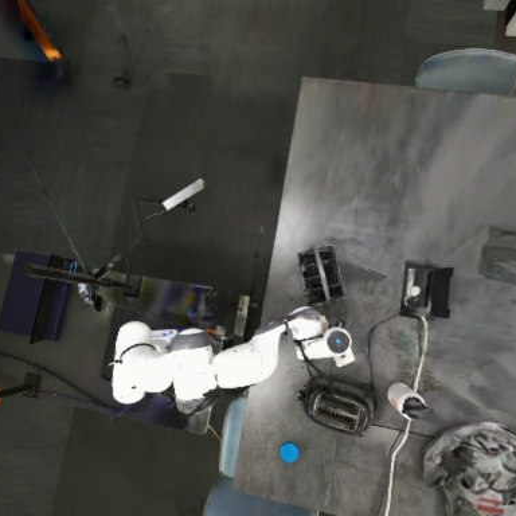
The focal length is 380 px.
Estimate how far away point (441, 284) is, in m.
1.507
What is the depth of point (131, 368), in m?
1.035
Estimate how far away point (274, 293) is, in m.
1.612
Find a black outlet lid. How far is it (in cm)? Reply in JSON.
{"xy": [441, 286], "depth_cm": 150.4}
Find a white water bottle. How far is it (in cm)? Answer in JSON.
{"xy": [398, 394], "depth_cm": 135.3}
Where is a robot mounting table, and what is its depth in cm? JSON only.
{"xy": [129, 294], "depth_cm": 166.4}
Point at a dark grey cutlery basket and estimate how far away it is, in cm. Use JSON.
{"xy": [328, 247], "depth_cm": 153.2}
